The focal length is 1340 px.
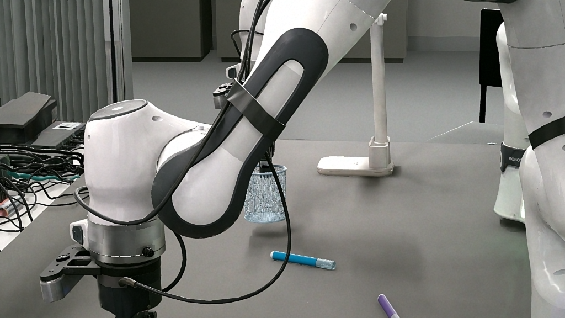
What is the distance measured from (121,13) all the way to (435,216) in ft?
3.578

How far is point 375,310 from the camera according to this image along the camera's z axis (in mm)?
2210

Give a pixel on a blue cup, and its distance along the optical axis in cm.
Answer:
[273,218], 259.1 cm

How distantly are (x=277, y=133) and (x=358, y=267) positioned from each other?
1024mm

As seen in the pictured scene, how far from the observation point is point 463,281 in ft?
7.678

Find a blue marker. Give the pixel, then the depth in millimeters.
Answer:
(294, 258), 2443 millimeters

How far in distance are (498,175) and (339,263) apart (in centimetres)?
69.8

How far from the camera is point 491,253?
2486 millimetres

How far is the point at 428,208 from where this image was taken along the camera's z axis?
277.3cm

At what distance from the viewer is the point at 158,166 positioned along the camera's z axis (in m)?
1.487

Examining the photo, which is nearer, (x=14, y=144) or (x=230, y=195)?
(x=230, y=195)

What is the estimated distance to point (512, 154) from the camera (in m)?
2.592

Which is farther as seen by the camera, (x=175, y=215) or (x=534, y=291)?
(x=534, y=291)

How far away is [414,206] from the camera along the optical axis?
2790 millimetres

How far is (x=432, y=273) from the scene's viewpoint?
7.824 feet

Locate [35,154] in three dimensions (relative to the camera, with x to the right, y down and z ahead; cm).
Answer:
(-55.3, -0.9, 299.7)

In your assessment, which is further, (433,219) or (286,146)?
(286,146)

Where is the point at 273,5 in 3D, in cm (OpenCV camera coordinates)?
(-0.9, -17.0, 147.8)

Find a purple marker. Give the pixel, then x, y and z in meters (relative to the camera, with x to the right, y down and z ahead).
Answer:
[381,301], at (0.164, 0.236, 2.220)

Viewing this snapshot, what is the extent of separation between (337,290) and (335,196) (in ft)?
1.925

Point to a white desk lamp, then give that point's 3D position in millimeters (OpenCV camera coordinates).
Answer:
(382, 165), at (226, 14, 3022)
